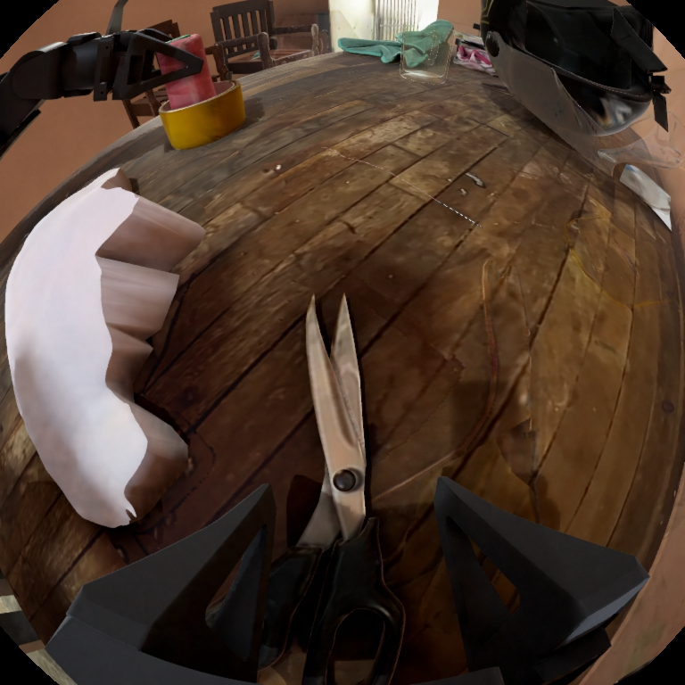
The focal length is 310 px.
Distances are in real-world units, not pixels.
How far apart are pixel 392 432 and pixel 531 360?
0.084 metres

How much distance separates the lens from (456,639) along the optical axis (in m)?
0.082

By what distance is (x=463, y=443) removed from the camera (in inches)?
4.88

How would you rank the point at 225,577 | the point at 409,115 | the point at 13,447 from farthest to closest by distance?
the point at 409,115
the point at 13,447
the point at 225,577

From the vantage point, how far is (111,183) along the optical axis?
0.178m

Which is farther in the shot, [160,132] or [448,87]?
[448,87]

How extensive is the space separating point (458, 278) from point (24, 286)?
281mm

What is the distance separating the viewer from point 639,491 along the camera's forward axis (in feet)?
0.337

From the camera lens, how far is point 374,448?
124 mm

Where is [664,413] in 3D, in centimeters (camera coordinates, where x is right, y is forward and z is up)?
(22.0, 12.1, -4.8)

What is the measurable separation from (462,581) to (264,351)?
0.127 meters

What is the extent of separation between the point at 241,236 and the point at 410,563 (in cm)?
20.0

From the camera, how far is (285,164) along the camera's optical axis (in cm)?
21.8

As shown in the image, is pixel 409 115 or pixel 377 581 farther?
pixel 409 115

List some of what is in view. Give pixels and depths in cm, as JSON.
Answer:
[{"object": "white paper sheet", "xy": [634, 180], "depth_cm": 25.7}, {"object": "clear cup", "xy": [432, 41], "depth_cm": 27.1}, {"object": "black handled scissors", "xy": [344, 577], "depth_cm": 9.1}, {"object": "white fabric", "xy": [116, 255], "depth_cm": 13.6}, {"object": "black helmet", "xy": [563, 76], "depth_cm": 17.1}, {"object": "teal towel", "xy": [386, 53], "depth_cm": 41.2}]

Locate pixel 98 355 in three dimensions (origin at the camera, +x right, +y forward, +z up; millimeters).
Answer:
(-122, 120, -6)

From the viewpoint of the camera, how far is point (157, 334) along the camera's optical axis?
0.491 feet

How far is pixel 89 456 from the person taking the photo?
0.096m
